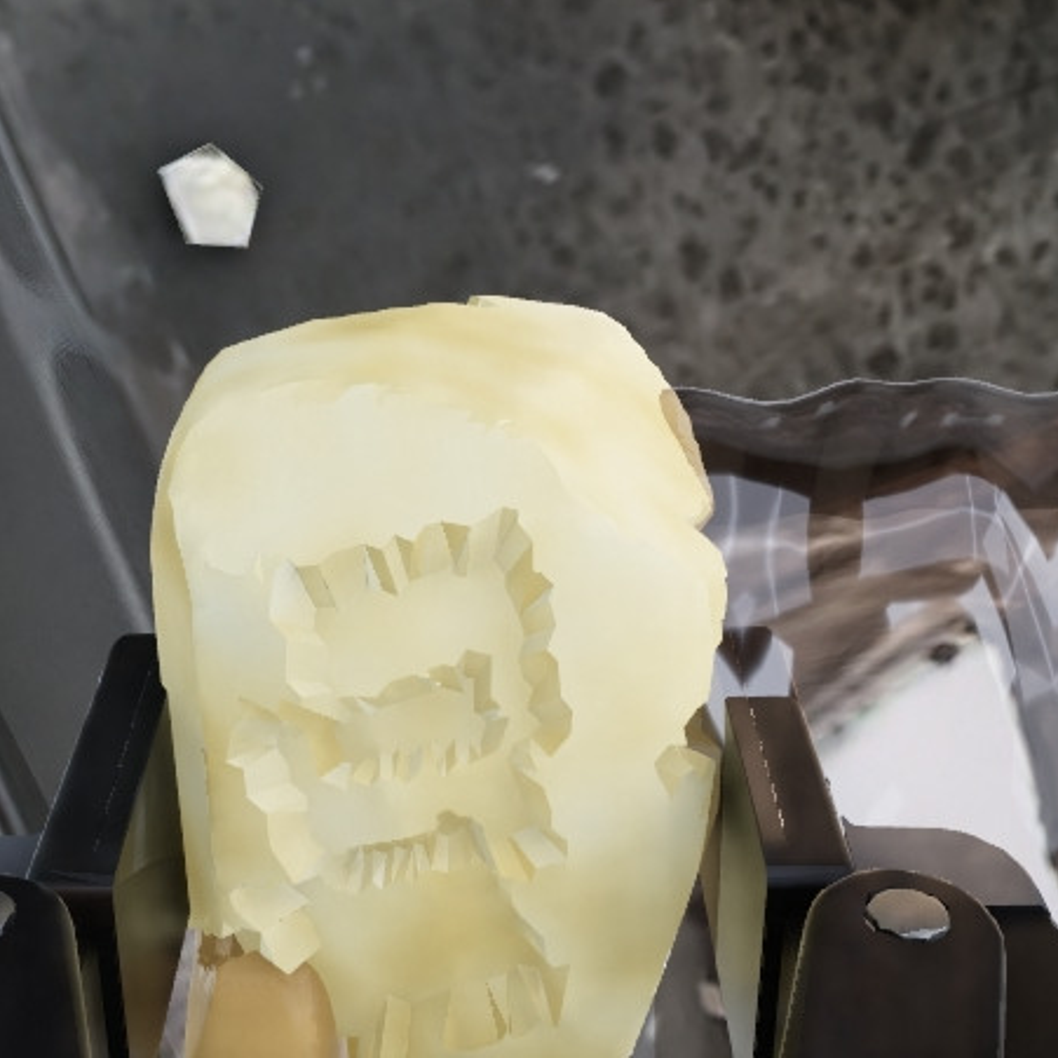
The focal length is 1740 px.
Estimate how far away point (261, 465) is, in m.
0.125
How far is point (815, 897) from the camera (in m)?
0.114
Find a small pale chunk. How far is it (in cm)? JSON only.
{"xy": [202, 179], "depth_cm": 38.2}
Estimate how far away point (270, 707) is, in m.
0.128
